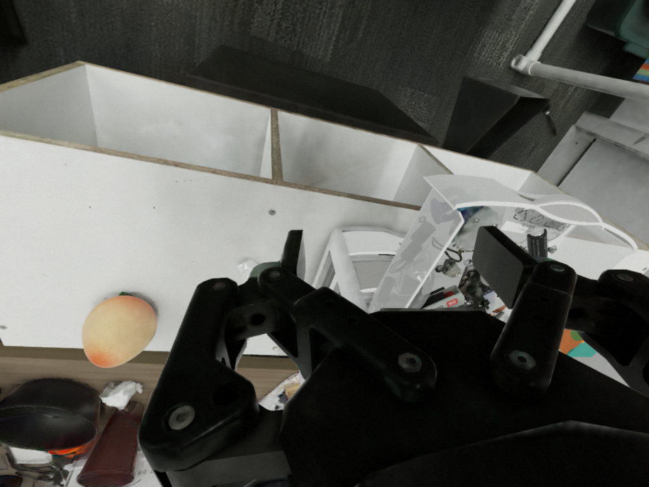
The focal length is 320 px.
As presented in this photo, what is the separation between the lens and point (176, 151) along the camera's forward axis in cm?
58.5

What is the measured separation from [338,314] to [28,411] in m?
0.85

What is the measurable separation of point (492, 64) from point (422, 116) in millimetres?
262

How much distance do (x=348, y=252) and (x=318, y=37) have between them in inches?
33.56

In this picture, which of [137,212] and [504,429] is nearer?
[504,429]

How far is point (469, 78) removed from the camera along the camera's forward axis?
1.01 meters

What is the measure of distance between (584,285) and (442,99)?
1.14m

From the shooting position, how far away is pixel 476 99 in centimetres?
98.7

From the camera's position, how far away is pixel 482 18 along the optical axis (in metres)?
0.95

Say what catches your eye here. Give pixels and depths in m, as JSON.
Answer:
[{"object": "peach", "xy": [123, 328], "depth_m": 0.346}]

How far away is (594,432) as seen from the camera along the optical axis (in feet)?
0.12

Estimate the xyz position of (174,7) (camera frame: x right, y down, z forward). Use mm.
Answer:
(-400, -628, 841)

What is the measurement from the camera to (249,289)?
0.373ft

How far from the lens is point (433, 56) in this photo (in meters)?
1.00

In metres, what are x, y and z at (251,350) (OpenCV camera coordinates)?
(-0.114, 0.166, 0.490)

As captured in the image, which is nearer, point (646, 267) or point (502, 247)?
point (502, 247)

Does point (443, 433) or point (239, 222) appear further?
point (239, 222)

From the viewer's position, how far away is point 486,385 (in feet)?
0.24
